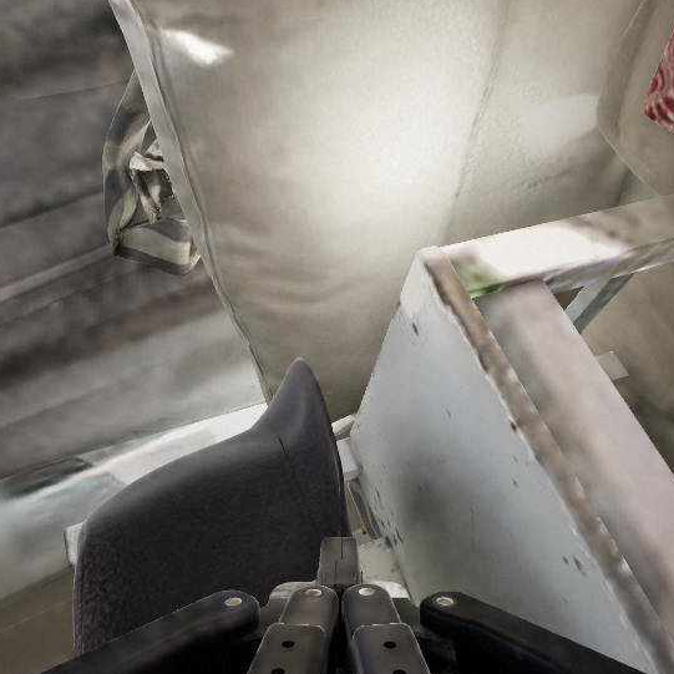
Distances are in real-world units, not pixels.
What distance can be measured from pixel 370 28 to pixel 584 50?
17.3 cm

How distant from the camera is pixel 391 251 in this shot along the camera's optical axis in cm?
46.3

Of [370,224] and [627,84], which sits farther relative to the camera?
[370,224]

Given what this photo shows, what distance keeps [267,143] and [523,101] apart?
194 mm

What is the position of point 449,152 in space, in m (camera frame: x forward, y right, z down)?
(0.407, 0.081, -0.134)

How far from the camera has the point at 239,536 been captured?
0.704 ft

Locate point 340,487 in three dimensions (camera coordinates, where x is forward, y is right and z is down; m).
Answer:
(0.199, 0.001, 0.053)

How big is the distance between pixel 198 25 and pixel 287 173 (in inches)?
4.10

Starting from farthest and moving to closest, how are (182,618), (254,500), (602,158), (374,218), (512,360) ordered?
1. (602,158)
2. (374,218)
3. (512,360)
4. (254,500)
5. (182,618)

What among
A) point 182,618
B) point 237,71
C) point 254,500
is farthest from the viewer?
point 237,71

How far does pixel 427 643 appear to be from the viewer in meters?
0.128

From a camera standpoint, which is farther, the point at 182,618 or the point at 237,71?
the point at 237,71

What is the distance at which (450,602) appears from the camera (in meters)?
0.131

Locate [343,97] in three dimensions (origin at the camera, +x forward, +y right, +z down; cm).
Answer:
(34.4, 0.4, -14.6)

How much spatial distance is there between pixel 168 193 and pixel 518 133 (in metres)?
0.311

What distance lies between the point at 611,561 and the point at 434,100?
0.285 m

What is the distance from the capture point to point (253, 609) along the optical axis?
0.130 meters

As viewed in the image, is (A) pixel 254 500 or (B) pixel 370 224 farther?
(B) pixel 370 224

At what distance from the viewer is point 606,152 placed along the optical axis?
18.65 inches

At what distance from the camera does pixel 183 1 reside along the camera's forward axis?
1.011ft

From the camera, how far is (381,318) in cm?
53.1

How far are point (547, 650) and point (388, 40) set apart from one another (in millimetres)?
315

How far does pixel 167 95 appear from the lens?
36.3 centimetres
